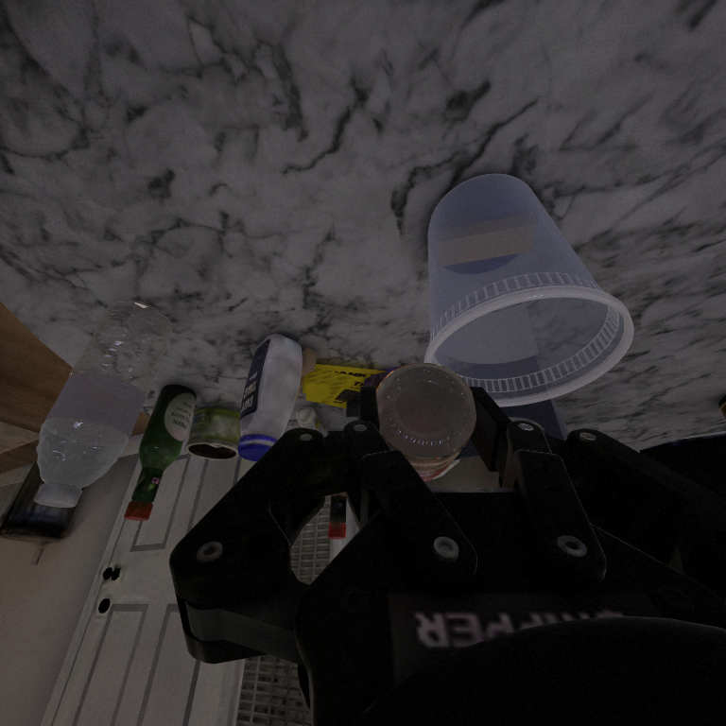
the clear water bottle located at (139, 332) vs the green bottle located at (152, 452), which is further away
the green bottle

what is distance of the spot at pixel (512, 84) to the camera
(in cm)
21.6cm

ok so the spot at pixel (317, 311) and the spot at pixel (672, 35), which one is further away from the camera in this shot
the spot at pixel (317, 311)

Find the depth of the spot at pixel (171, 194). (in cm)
27.4cm

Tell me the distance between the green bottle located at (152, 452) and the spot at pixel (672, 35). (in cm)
58.5cm

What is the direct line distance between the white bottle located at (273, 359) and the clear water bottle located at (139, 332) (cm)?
13.1cm

